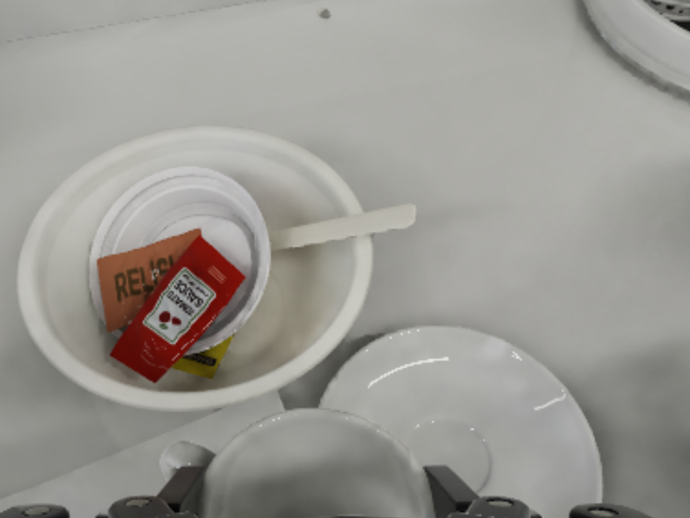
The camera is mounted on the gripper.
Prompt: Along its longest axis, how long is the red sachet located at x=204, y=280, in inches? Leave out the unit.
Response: 2.6

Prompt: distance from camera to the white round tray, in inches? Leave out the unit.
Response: 14.7

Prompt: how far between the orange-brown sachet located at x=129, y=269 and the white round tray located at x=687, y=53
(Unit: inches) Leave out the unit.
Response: 14.8

